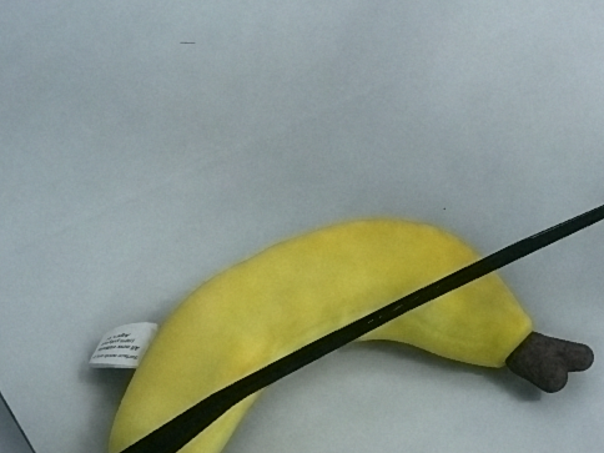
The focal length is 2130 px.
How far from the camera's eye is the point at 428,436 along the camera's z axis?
2.685 feet

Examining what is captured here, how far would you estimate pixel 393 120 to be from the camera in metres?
0.924

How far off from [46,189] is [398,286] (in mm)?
169

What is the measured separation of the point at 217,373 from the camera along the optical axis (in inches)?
31.10

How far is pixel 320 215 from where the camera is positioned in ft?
2.917

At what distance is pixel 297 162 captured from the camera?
0.908m

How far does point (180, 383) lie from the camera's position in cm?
78.7

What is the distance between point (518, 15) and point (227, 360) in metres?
0.258

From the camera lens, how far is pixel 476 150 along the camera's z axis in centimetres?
91.3

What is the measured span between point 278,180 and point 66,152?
0.298 ft

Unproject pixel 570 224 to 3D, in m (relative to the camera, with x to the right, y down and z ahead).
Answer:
(0.076, -0.001, 0.598)

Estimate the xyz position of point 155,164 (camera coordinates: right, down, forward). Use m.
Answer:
(-0.062, -0.026, 0.906)

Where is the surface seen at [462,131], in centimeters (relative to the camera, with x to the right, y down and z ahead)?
(6.9, -4.1, 92.0)

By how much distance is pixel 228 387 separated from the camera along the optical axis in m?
0.596

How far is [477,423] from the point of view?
82.2cm
